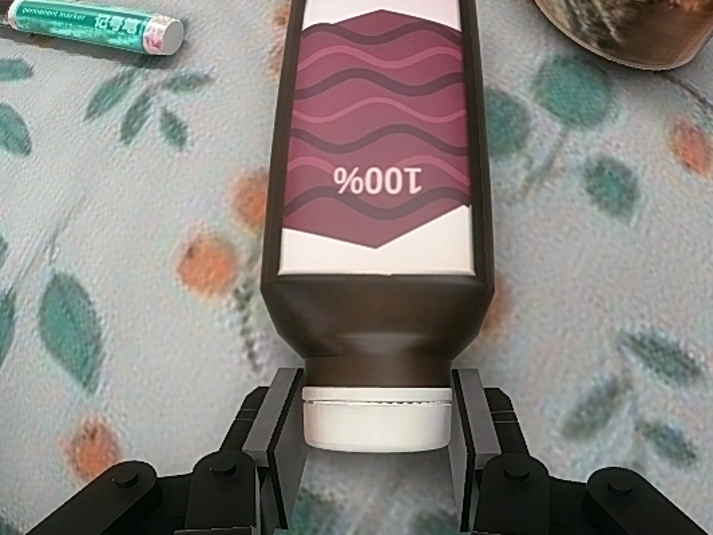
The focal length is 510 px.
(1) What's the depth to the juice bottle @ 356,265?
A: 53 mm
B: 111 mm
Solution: B: 111 mm
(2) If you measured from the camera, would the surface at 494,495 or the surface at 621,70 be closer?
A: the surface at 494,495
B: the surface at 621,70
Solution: A: the surface at 494,495
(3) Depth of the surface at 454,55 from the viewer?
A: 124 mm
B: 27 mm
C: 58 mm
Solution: A: 124 mm
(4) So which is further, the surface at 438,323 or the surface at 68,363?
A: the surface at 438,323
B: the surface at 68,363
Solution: B: the surface at 68,363
